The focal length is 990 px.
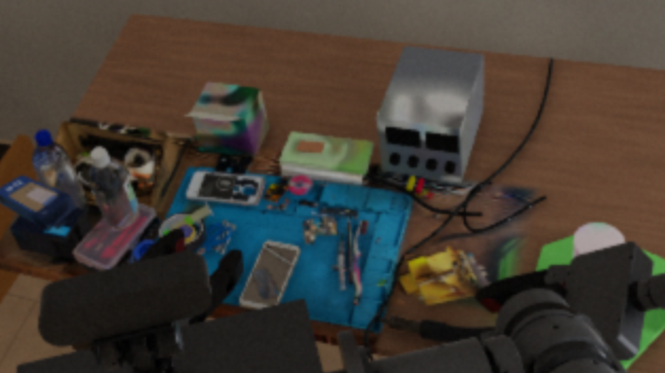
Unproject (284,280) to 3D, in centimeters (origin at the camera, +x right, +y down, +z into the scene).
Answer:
(-8.7, 17.1, 181.4)

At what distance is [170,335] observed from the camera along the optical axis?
89.6 cm

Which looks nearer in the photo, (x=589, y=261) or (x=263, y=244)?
(x=589, y=261)

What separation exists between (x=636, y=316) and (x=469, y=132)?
0.573 m

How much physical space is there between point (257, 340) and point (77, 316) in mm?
237

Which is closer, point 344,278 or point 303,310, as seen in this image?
point 303,310

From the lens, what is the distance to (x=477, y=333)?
1.671 meters

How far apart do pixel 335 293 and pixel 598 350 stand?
2.567 ft

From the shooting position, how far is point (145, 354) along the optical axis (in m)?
0.894

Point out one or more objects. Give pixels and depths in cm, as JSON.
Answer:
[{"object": "clear bottle", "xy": [111, 185], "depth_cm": 179.8}, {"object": "grey power supply", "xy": [439, 81], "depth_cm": 190.7}, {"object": "blue silicone mat", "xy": [267, 225], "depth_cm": 191.4}, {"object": "pale green box", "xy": [301, 149], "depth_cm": 198.1}]

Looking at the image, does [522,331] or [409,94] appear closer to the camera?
[522,331]

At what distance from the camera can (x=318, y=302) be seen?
1.789 m

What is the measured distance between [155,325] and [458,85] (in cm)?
113.5

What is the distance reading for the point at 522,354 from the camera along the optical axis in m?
1.070

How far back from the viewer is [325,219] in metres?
1.904

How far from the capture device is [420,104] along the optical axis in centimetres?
187.2

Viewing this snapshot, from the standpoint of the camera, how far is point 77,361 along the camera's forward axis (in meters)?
1.040

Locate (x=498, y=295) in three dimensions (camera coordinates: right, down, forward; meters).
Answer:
(0.266, 0.176, 1.669)
